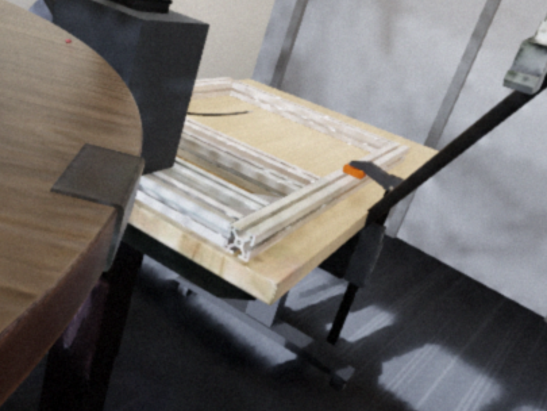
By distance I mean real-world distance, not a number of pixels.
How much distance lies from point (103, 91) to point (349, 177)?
720 millimetres

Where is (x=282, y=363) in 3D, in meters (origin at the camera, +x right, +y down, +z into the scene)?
(0.026, 0.492, 1.816)

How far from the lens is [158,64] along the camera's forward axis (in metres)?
0.670

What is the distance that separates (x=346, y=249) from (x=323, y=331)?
107.1 cm

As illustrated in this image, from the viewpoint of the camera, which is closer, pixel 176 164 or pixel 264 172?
pixel 176 164

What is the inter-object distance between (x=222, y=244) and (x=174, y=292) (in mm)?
1297

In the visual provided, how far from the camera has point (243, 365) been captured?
5.710 ft

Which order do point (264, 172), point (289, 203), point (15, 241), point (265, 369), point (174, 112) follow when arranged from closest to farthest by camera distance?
point (15, 241) < point (174, 112) < point (289, 203) < point (264, 172) < point (265, 369)

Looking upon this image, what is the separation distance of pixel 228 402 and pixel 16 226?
151.7 cm

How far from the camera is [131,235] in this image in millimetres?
788

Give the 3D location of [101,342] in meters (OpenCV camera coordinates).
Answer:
(-0.275, 0.220, 0.893)

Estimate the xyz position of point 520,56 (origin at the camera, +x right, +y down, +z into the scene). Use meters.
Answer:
(0.189, -0.116, 0.450)

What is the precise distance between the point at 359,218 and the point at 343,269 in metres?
0.143

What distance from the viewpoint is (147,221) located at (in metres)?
0.747

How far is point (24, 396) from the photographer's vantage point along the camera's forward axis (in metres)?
1.359

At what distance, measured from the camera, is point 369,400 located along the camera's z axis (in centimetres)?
179.7

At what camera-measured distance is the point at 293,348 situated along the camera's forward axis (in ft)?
5.750

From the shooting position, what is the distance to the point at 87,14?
0.641m

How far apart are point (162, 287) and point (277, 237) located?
1280 mm

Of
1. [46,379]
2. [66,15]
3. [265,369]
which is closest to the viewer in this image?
[66,15]

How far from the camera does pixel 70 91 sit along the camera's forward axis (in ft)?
0.977

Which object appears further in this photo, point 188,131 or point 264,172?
point 188,131

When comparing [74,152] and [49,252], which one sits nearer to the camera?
[49,252]
